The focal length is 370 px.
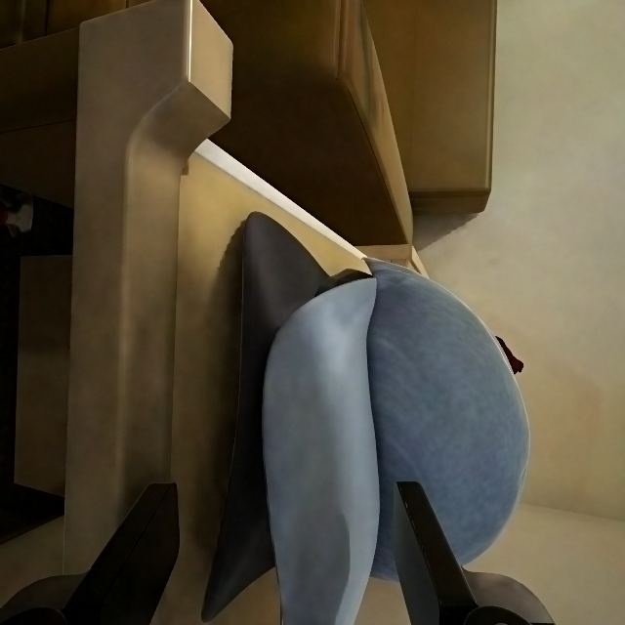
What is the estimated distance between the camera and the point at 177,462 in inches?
4.60

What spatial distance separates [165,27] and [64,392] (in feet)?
2.139

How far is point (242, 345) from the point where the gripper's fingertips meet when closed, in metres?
0.046

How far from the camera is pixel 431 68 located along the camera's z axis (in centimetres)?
81.6

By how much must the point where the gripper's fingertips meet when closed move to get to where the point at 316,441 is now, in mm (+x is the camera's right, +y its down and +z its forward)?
(8, -16, 2)

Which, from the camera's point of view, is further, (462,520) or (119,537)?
(462,520)

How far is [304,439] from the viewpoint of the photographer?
3.99 inches

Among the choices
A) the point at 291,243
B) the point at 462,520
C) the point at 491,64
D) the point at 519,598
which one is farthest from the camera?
the point at 491,64

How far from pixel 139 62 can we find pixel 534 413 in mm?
993

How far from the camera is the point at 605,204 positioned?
839 millimetres

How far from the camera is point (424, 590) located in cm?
7.1

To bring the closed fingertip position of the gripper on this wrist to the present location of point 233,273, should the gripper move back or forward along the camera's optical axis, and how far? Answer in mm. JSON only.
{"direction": "forward", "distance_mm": 39}

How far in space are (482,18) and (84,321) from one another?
105.3 cm

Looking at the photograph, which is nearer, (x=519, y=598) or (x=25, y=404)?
(x=519, y=598)

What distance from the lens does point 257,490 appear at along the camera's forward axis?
0.361 feet

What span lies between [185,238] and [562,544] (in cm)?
88.8

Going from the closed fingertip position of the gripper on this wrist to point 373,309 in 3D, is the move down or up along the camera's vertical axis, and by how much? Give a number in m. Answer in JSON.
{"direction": "up", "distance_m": 0.055}

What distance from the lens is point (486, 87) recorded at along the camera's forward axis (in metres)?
0.806

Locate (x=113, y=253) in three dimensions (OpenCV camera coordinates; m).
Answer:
(-0.051, -0.015, 0.096)

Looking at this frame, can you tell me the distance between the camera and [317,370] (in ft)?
0.393

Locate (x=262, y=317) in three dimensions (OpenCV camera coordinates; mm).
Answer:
(-16, 2, 121)

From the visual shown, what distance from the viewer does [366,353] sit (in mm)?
153

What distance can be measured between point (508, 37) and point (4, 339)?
131.0 cm

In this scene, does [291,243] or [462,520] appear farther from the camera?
[291,243]

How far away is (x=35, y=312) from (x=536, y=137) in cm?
111.5

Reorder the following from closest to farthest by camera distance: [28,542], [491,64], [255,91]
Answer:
[255,91] → [28,542] → [491,64]

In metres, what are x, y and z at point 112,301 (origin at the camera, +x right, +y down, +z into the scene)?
(-0.051, -0.003, 0.096)
